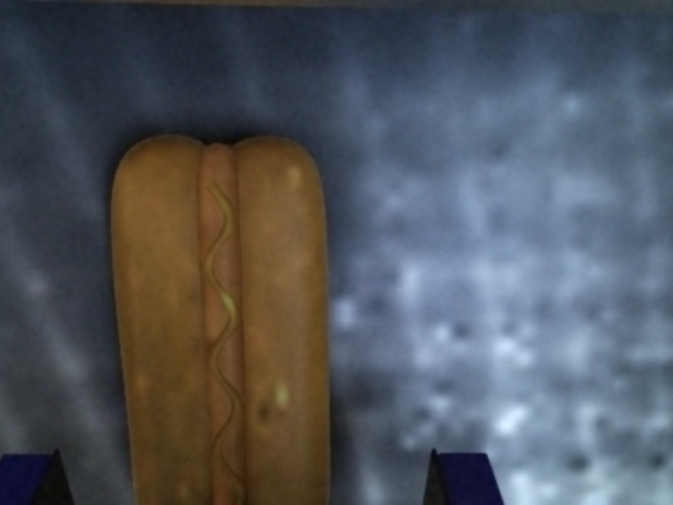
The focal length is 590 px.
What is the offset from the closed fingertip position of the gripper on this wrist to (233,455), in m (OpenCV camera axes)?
(-0.004, -0.002, 0.007)

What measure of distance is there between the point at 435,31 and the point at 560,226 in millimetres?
60

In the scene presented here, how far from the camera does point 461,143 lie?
0.504ft

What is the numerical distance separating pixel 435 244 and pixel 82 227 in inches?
3.66

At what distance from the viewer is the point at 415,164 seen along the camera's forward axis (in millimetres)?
154

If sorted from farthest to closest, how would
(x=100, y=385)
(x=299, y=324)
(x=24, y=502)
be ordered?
1. (x=100, y=385)
2. (x=299, y=324)
3. (x=24, y=502)

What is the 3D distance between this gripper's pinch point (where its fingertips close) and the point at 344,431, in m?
0.041

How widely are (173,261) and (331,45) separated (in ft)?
0.218

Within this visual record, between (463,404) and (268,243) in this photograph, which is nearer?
(268,243)

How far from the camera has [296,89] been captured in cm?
14.8

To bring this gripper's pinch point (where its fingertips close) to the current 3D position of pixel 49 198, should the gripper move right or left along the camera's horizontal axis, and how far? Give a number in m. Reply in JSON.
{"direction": "left", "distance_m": 0.054}

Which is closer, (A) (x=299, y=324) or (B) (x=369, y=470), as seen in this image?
(A) (x=299, y=324)

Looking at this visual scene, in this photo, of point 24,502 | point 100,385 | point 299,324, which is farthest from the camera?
point 100,385

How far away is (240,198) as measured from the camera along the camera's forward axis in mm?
129

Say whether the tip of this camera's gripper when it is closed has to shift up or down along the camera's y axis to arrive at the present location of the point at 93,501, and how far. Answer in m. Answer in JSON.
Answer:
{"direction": "down", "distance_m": 0.020}

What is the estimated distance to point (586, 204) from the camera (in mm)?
159

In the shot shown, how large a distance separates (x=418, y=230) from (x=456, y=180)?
0.053 ft

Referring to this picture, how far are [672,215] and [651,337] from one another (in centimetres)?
3.4

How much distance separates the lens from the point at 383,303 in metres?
0.159

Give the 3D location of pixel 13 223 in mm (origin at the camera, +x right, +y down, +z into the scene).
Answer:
(-84, -7, 147)

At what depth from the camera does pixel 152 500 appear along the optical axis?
139 millimetres

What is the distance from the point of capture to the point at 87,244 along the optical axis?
0.492 feet

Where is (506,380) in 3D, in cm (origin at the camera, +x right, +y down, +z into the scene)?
(4.7, 3.6, 16.6)

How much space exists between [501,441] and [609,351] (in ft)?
0.127

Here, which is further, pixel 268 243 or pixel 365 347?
pixel 365 347

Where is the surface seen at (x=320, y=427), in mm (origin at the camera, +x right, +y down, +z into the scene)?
(-4, 42, 142)

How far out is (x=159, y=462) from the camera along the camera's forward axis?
5.41 inches
